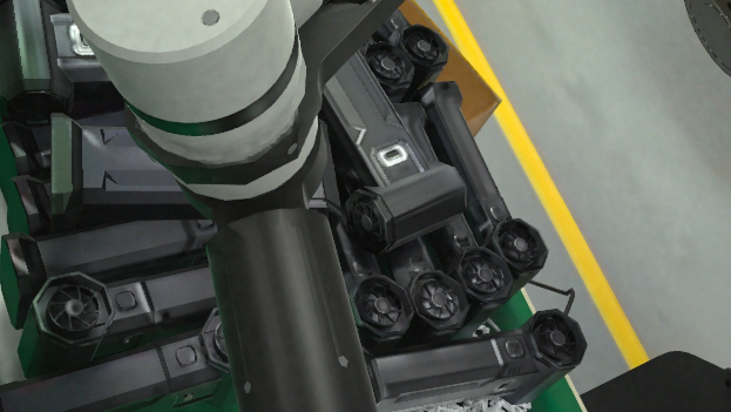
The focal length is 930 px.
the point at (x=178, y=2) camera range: 23 centimeters
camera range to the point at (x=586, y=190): 177 centimeters
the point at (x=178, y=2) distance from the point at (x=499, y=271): 39 centimeters
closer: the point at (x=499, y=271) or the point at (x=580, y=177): the point at (x=499, y=271)
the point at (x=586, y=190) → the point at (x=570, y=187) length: 3 centimeters
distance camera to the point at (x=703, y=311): 173 centimeters
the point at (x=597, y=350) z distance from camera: 158 centimeters
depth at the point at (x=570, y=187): 176 centimeters
